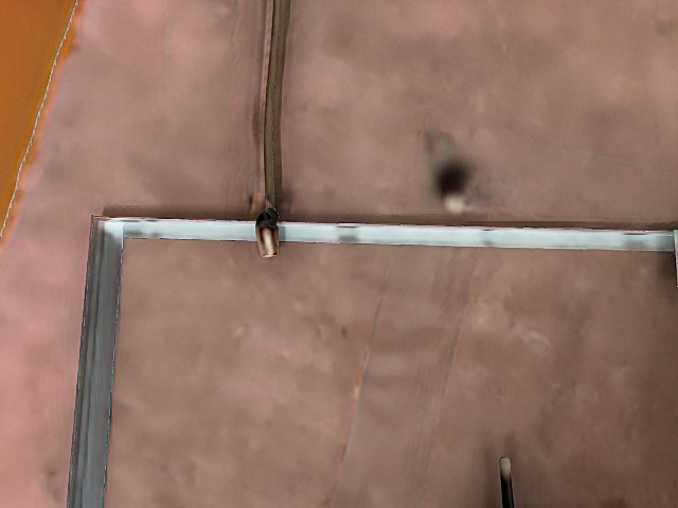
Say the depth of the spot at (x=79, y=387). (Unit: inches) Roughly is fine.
8 in
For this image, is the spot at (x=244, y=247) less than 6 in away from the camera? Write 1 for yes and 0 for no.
0
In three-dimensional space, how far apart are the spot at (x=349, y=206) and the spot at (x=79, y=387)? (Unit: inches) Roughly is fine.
3 in
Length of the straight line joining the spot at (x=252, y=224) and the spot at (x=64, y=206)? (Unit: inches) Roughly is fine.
2 in
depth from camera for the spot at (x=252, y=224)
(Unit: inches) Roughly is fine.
8 in
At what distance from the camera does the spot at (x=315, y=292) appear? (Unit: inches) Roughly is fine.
8 in
